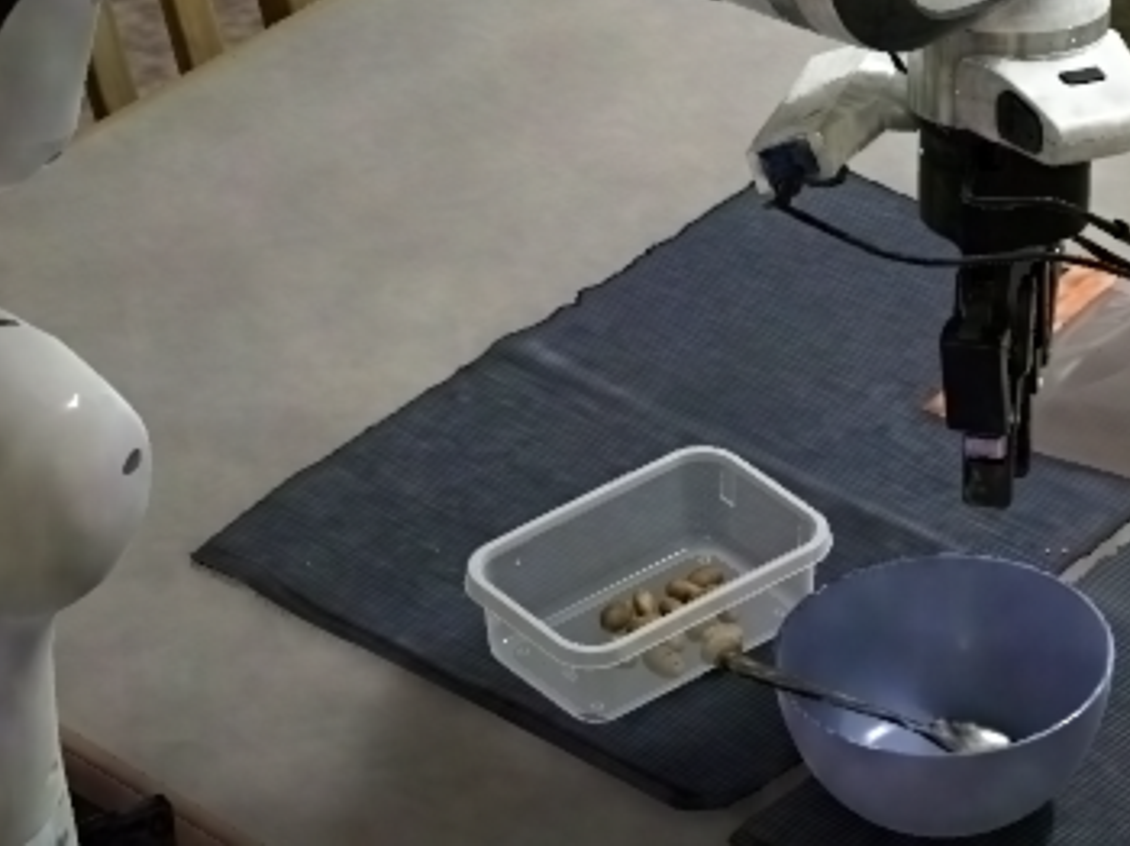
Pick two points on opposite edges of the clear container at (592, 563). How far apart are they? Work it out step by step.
Real size ≈ 15.9 cm
Edge pixels: (496, 658), (805, 503)
Apparent size = sqrt((805 - 496)^2 + (658 - 503)^2) = 346 px
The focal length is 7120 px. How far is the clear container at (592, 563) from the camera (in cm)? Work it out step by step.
Depth = focal length * real size / apparent size = 7120 * 15.9 / 346 = 327.2 cm
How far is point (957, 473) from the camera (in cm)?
337.4
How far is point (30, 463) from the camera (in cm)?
267.9
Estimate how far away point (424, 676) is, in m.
3.253
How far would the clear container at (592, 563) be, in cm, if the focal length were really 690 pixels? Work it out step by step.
Depth = focal length * real size / apparent size = 690 * 15.9 / 346 = 31.7 cm
